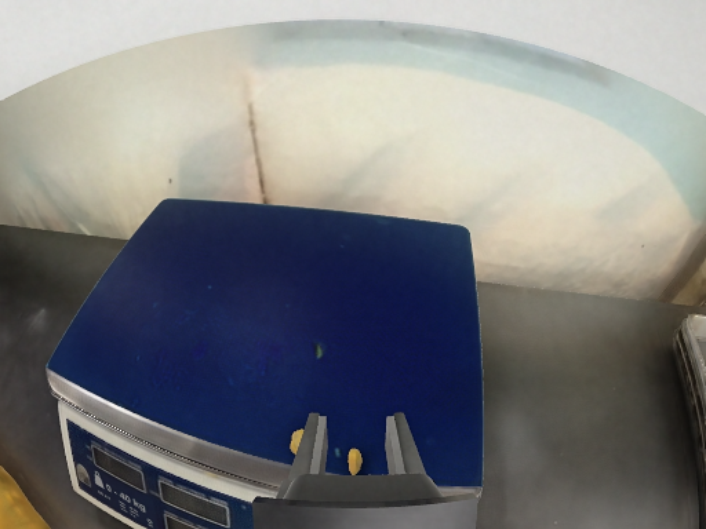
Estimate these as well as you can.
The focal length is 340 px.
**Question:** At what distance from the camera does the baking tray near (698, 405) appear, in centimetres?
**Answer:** 21.7

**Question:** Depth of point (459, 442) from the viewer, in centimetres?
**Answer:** 16.5

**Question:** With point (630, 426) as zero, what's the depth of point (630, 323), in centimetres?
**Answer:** 9.4

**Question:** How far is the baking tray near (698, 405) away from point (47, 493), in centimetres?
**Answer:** 72.1

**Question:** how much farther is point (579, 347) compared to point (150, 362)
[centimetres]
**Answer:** 13.1

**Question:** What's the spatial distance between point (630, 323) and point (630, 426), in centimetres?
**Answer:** 15.4

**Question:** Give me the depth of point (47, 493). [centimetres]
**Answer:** 18.7

